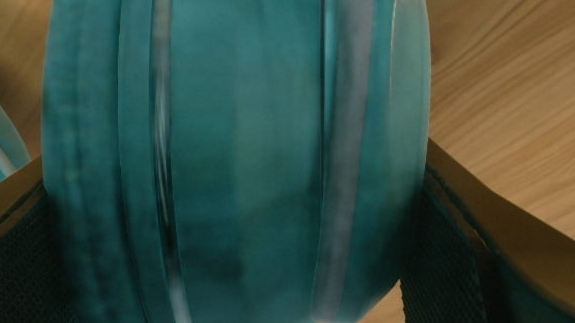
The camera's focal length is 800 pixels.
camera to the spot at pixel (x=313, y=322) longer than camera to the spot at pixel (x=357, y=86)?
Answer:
Yep
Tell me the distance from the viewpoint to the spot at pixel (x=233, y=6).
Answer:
About 10.1cm
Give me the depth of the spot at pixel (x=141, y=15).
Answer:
About 10.2cm
